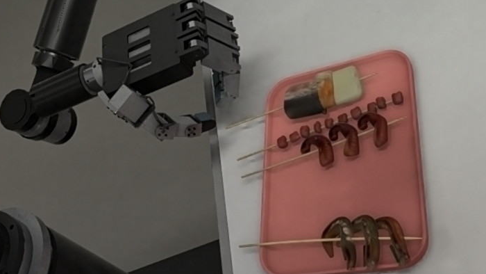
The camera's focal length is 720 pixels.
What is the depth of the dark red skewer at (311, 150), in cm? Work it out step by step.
Real size ≈ 23.0 cm
Edges: (240, 176), (402, 119)
Size in the image = √((402 − 240)² + (176 − 119)²) = 172 px
Distance = focal length × real size / size in the image = 720 × 23.0 / 172 = 96.3 cm
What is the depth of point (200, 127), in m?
0.98
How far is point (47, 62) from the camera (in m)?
1.06
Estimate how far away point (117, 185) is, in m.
2.24
